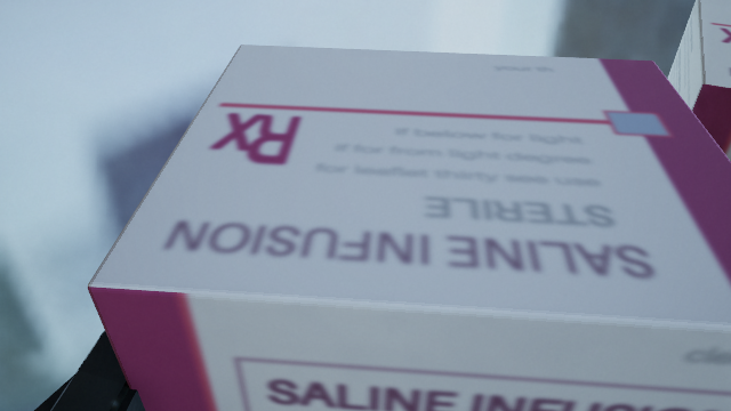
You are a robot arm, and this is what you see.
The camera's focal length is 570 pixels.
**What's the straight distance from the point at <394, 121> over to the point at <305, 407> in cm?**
around 4.1cm

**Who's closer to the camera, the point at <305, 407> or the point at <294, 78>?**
the point at <305, 407>

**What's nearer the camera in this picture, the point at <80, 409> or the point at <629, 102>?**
the point at <80, 409>

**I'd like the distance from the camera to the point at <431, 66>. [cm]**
around 9.8cm

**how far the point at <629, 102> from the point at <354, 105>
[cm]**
around 4.3cm

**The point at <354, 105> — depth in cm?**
around 8.7cm

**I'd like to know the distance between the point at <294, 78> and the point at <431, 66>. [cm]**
around 2.4cm

